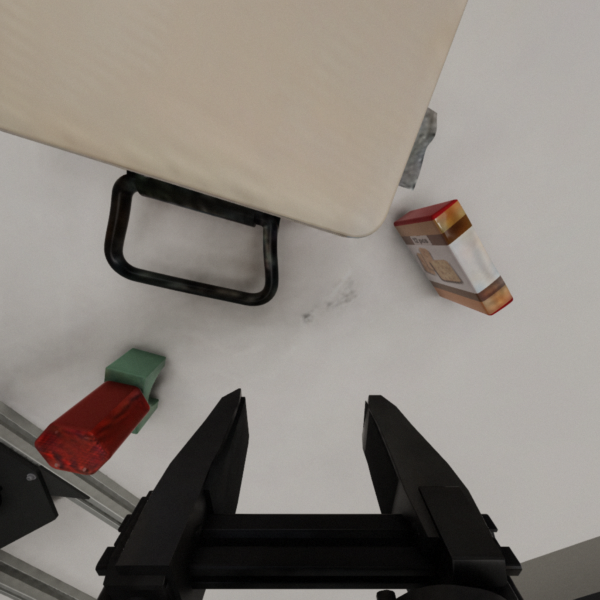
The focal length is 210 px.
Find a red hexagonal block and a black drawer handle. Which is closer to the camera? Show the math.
Red hexagonal block: pixel (97, 437), depth ≈ 12.9 cm
Black drawer handle: pixel (154, 190), depth ≈ 10.6 cm
Depths: 10.6 < 12.9
Closer to the camera: black drawer handle
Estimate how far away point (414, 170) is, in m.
0.151
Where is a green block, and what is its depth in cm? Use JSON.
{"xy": [135, 361], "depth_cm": 17.5}
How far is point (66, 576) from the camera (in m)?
0.288
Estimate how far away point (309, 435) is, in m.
0.222
